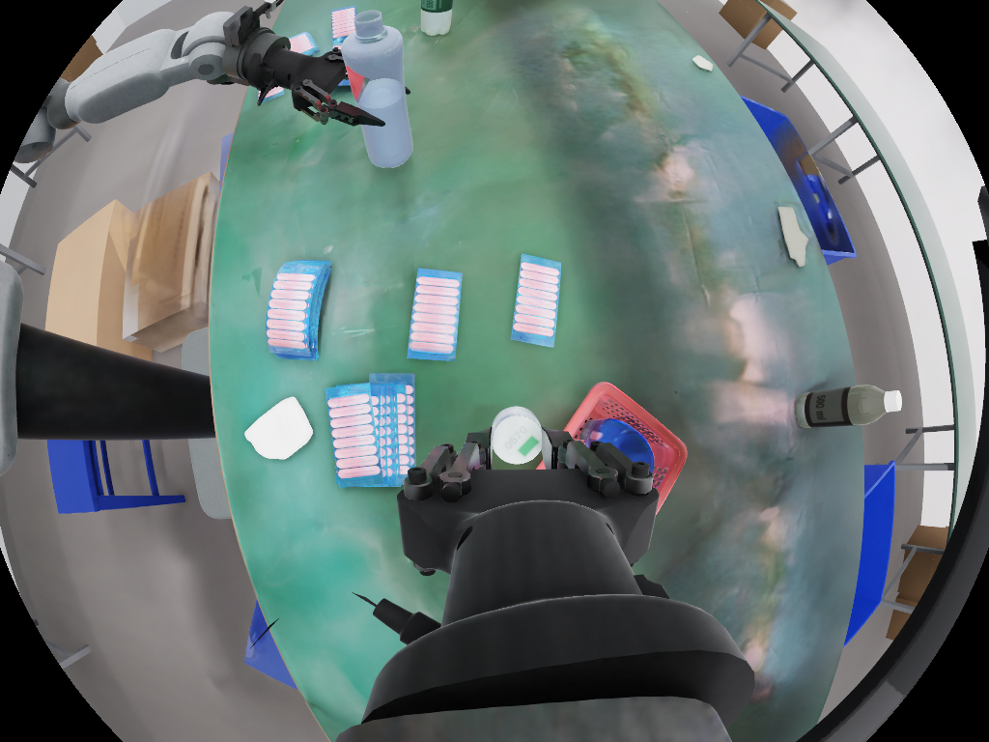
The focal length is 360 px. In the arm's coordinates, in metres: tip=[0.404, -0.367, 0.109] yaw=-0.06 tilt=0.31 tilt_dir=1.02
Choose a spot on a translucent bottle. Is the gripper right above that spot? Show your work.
Translucent bottle: pixel (371, 75)
Spot straight below the gripper: (483, 427)
Error right in the picture ≈ -0.135 m
Error up in the picture ≈ 0.329 m
Picture right, in the arm's axes = (cos(yaw), sin(yaw)) = (cos(-0.06), sin(-0.06)) = (0.998, -0.060)
Picture up, in the arm's axes = (-sin(yaw), cos(yaw)) = (0.060, 0.998)
Move = error right * picture right + error up * picture up = -0.135 * (0.998, -0.060) + 0.329 * (0.060, 0.998) = (-0.115, 0.336) m
Target = tip + move = (0.404, -0.367) + (-0.115, 0.336) = (0.289, -0.031) m
Distance to move = sqrt((-0.115)^2 + 0.336^2) = 0.355 m
Lined up (within 0.02 m)? 0.355 >= 0.02, so no
